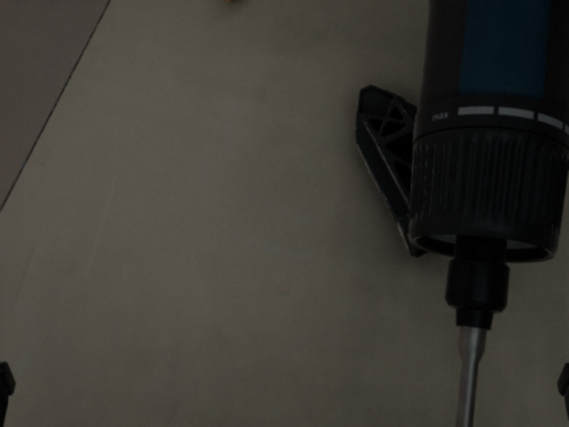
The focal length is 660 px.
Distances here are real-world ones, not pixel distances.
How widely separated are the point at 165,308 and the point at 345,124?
111 mm

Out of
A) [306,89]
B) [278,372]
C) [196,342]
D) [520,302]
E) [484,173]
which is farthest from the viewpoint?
[306,89]

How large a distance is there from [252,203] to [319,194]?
1.25 inches

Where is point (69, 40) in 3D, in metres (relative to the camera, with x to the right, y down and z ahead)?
(-0.127, -0.102, 0.390)

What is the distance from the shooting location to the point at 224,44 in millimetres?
334

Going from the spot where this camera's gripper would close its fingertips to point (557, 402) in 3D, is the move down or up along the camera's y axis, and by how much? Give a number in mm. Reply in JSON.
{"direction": "down", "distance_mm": 36}

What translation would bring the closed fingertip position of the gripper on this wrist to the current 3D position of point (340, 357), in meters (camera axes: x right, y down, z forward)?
(0.020, 0.030, 0.147)

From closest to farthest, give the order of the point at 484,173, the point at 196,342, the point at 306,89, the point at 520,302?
the point at 484,173 < the point at 520,302 < the point at 196,342 < the point at 306,89

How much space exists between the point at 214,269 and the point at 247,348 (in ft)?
0.130

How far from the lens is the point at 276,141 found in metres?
0.295

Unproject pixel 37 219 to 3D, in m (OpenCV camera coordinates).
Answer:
(-0.128, 0.003, 0.342)

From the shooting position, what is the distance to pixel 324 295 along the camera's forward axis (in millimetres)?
256

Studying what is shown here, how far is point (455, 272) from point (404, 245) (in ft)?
0.314

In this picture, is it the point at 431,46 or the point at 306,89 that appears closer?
the point at 431,46

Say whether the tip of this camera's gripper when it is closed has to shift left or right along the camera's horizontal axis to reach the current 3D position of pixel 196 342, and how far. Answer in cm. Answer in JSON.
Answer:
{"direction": "left", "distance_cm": 3.7}

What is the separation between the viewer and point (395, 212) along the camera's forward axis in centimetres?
24.2

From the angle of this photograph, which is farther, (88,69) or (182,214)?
(88,69)

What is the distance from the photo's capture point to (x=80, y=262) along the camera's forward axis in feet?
1.041

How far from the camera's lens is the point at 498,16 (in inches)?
5.98

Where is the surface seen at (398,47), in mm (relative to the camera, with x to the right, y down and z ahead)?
(50, -72, 287)

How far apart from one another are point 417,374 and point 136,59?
0.752 ft

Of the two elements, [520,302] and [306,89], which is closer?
[520,302]

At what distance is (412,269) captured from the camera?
245mm

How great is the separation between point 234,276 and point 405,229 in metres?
0.082

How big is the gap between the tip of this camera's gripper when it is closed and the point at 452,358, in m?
0.144

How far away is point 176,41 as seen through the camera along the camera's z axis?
13.80 inches

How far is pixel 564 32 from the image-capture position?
0.154 metres
